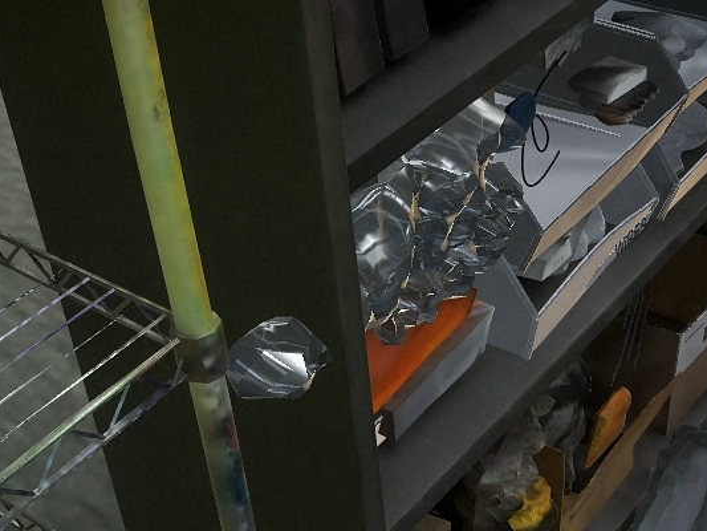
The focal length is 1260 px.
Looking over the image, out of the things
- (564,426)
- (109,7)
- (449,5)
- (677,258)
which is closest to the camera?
(109,7)

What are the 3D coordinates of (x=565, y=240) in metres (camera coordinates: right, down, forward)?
(0.220, -0.025, 1.306)

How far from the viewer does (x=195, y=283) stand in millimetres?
767

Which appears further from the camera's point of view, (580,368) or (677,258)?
(677,258)

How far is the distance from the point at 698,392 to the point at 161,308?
3.626ft

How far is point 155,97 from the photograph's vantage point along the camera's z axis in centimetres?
69.5

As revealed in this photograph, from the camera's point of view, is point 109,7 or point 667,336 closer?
point 109,7

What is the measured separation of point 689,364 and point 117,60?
115.7 centimetres

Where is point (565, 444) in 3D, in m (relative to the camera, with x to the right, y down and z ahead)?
(0.266, 0.224, 1.581)

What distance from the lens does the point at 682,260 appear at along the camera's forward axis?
5.973 ft

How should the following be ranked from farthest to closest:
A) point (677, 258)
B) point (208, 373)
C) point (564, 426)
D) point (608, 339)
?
point (677, 258) → point (608, 339) → point (564, 426) → point (208, 373)

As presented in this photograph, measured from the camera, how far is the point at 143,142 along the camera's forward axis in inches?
27.90

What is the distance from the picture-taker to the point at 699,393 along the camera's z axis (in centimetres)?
173.7

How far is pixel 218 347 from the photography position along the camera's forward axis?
0.79 meters

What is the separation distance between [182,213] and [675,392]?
108.3 centimetres

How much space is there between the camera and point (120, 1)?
0.66m

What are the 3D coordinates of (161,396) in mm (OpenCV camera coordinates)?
(-121, 82, 786)

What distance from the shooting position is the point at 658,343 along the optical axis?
5.330 ft

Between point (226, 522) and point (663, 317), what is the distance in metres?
1.15

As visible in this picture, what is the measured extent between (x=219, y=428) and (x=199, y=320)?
8.9 cm

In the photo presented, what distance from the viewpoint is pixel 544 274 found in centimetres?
127.6

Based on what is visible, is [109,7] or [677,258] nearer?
[109,7]

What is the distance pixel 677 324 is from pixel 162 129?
131.4cm
